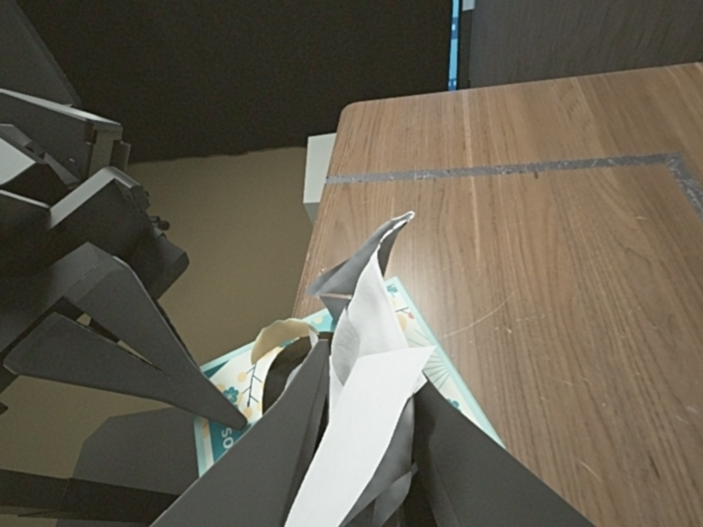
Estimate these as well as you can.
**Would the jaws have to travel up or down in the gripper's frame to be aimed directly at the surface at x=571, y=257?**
Down

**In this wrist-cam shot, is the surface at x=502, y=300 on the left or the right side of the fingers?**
Right

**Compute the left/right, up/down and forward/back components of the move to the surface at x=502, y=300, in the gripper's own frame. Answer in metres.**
Right 0.16 m, then down 0.16 m, then forward 0.24 m

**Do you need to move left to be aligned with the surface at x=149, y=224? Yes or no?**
Yes

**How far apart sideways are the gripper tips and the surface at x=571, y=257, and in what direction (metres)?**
Right 0.25 m

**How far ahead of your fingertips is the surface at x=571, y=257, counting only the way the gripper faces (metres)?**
0.27 m

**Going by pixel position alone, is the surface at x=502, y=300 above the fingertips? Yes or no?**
Yes

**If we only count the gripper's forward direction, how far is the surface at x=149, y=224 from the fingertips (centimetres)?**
9 cm

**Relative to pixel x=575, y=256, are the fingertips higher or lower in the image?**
Lower

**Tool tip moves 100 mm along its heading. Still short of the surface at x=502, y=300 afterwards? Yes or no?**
Yes

